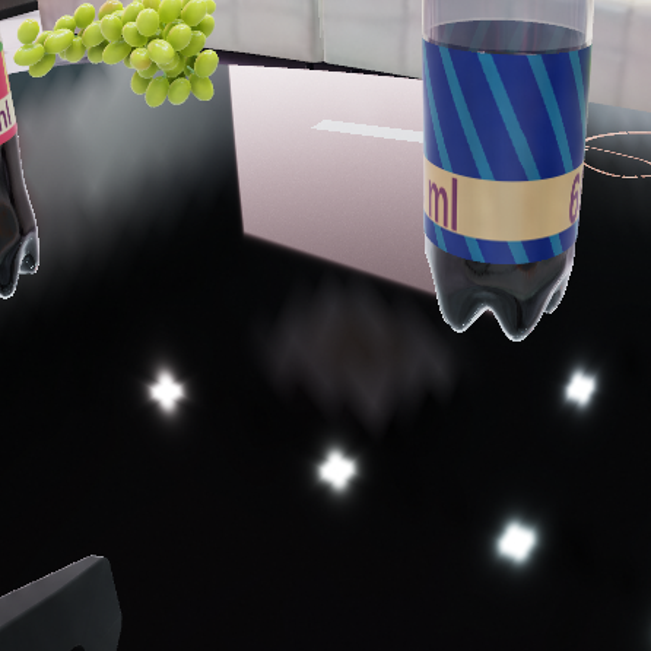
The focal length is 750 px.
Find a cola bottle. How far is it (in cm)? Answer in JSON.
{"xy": [508, 120], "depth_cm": 25.4}
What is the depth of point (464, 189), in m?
0.273
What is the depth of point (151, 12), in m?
0.583
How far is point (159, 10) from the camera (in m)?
0.603
